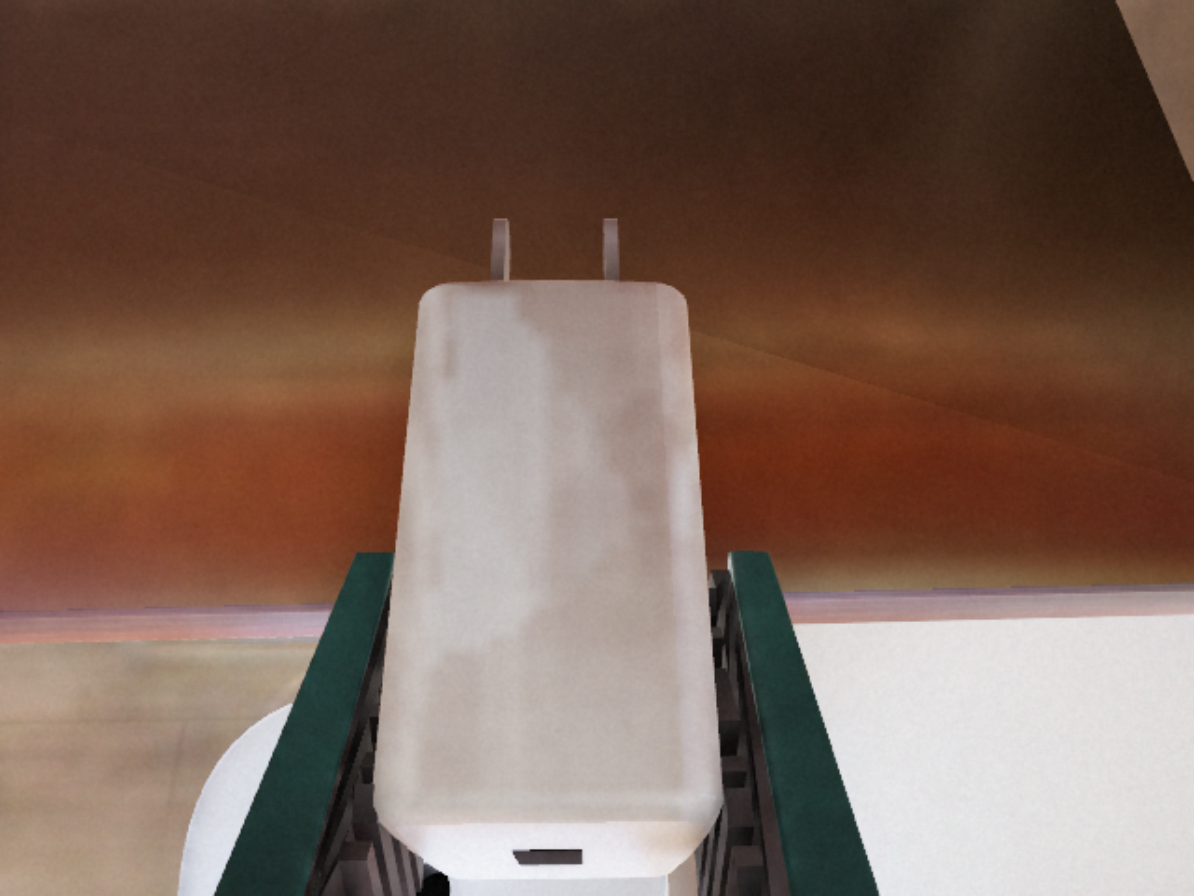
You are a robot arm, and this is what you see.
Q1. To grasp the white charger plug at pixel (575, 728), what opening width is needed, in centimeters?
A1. 2.7 centimeters

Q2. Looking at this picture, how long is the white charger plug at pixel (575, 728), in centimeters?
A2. 6.0 centimeters

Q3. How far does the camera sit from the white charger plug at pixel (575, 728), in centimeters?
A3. 7.4 centimeters

